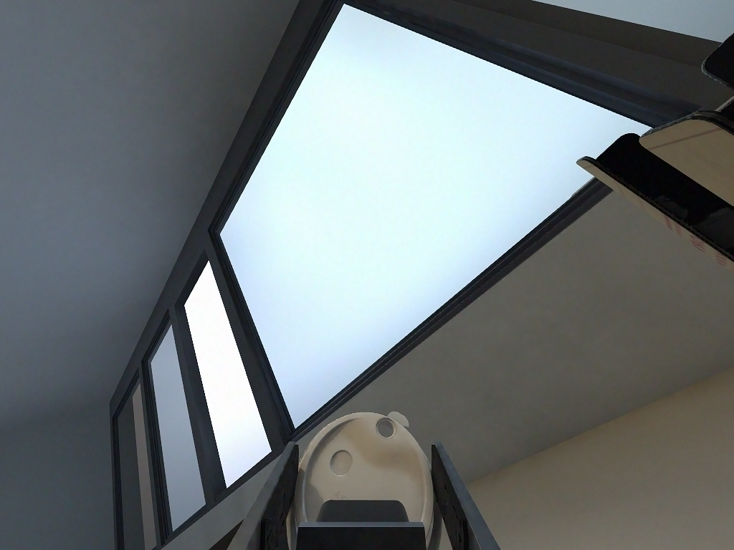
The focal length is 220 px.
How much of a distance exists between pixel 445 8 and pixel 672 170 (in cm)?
88.5

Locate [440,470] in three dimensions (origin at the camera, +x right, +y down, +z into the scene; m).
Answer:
(0.038, 0.101, 0.117)

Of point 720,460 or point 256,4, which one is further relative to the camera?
point 256,4

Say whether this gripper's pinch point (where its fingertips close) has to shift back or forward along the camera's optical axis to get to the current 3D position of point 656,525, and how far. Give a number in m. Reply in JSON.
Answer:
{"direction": "forward", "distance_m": 0.102}

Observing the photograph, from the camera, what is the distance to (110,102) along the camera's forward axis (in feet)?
3.38

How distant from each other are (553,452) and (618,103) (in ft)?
2.36

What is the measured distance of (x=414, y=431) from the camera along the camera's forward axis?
1.975 ft

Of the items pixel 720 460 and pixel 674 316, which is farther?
pixel 674 316

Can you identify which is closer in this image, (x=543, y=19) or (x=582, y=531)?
(x=582, y=531)

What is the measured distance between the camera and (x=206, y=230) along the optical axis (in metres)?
1.50

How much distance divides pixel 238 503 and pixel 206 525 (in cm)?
37.0

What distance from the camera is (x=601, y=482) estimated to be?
1.038 ft

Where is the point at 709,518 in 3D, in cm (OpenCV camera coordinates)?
(32.7, 23.2, 21.5)

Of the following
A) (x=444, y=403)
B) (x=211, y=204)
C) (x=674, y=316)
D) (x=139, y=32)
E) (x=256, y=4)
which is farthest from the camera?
(x=211, y=204)

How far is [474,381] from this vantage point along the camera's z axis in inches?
21.01

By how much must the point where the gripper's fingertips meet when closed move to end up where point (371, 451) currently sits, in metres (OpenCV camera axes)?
(0.004, 0.000, 0.009)

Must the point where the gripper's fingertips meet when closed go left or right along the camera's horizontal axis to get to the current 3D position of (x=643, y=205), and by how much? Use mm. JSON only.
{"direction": "right", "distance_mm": 209}

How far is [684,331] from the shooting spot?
0.37 metres

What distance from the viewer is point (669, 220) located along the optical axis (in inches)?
6.32

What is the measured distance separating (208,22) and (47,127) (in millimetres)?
843

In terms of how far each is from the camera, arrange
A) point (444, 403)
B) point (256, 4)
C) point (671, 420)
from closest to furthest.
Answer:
point (671, 420) → point (444, 403) → point (256, 4)

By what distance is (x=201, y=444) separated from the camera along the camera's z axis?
4.211 feet

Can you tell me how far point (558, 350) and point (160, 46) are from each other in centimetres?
182.4

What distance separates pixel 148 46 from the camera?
3.201 feet

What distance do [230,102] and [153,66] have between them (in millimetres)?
314

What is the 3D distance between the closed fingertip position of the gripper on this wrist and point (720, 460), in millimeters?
419

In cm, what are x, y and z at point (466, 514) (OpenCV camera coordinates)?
(4.1, 9.8, 9.2)
